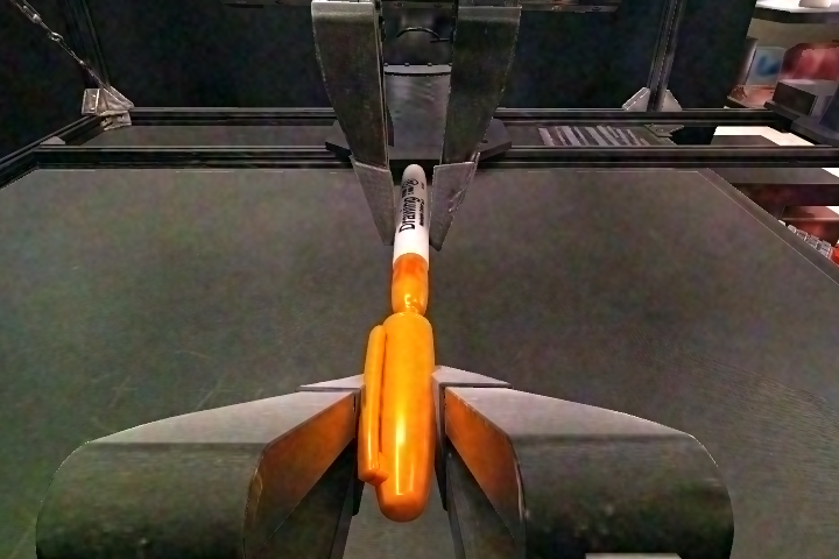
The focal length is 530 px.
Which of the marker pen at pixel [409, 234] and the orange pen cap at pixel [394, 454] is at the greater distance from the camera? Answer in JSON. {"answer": "marker pen"}
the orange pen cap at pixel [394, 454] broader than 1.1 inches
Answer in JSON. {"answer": false}
